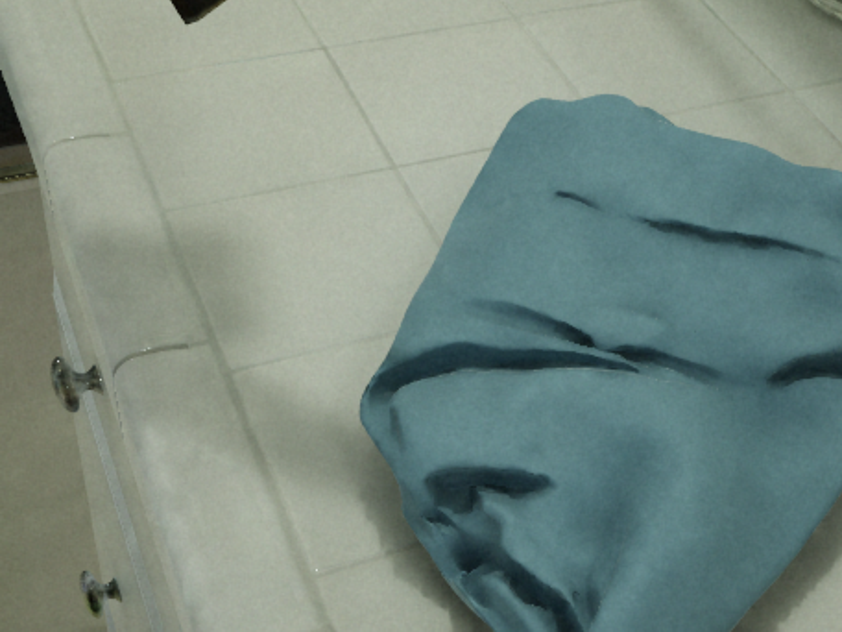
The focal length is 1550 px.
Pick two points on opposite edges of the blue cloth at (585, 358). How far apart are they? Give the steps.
Physical span ≈ 18.3 cm
Endpoints: (425, 275), (841, 492)
Apparent span = √((841 − 425)² + (492 − 275)²) = 469 px
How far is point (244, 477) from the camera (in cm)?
58.8
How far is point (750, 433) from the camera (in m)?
0.56
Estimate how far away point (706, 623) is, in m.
0.51
